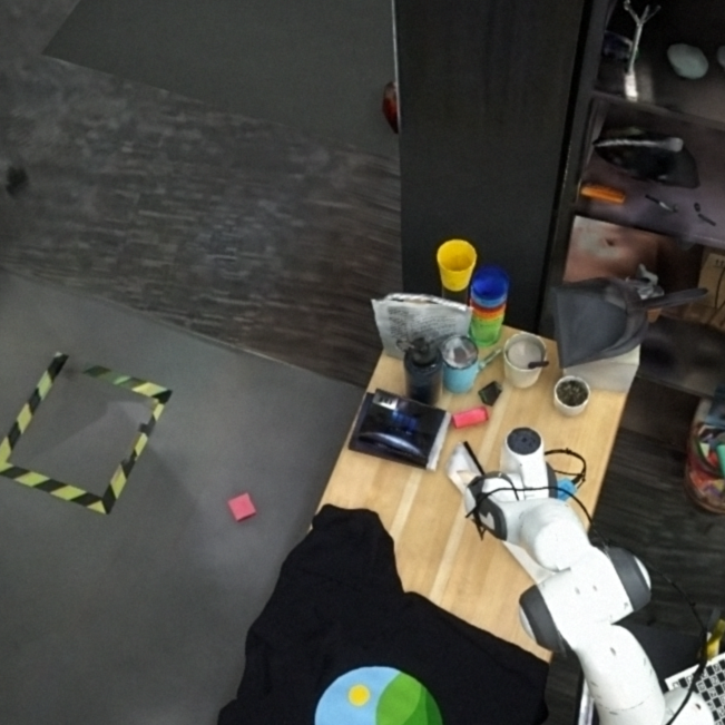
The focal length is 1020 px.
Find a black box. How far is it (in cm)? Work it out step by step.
Position in the image: (400, 427)
Edge pixels: (366, 413), (438, 437)
Size in pixels = √((438 - 366)² + (437 - 413)²) = 76 px
True size ≈ 17.9 cm
Distance = focal length · true size / size in pixels = 1020 · 17.9 / 76 = 240.2 cm
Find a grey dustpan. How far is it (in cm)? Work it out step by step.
Position in the image: (586, 322)
Edge pixels: (554, 328), (706, 294)
Size in pixels = √((706 - 554)² + (328 - 294)²) = 156 px
True size ≈ 34.6 cm
Distance = focal length · true size / size in pixels = 1020 · 34.6 / 156 = 226.2 cm
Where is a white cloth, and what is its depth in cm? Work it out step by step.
Position in the image: (463, 464)
Edge pixels: (450, 477), (475, 456)
Size in pixels = √((475 - 450)² + (477 - 456)²) = 33 px
True size ≈ 7.8 cm
Distance = focal length · true size / size in pixels = 1020 · 7.8 / 33 = 241.1 cm
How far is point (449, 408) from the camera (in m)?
2.460
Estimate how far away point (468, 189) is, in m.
2.556
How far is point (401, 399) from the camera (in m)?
2.409
